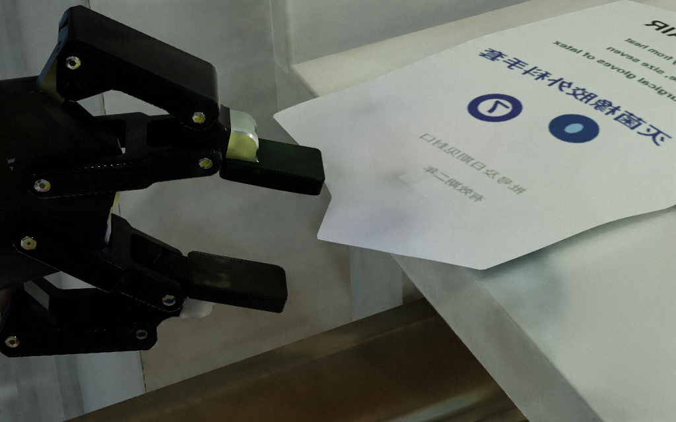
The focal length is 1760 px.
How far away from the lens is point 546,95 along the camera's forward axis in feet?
2.37

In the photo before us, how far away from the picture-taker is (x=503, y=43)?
2.500 feet

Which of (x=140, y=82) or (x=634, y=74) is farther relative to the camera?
(x=634, y=74)

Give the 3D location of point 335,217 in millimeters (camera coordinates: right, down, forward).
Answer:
(-1, 3, 659)

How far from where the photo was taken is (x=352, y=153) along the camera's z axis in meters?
0.70

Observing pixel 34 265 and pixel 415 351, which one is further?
pixel 415 351

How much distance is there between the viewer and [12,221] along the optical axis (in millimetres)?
627

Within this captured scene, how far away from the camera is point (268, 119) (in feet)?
2.64

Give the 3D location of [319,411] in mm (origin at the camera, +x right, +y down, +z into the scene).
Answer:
(-8, 91, 801)

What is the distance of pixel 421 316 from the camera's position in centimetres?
80.2

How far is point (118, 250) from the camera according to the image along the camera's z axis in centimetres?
64.6

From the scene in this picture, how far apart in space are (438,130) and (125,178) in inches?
5.77

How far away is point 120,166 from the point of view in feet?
2.01

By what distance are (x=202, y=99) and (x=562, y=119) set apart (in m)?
0.17

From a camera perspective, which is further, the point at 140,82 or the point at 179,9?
the point at 179,9

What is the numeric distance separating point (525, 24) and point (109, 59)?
0.25 m

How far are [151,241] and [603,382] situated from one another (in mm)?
181
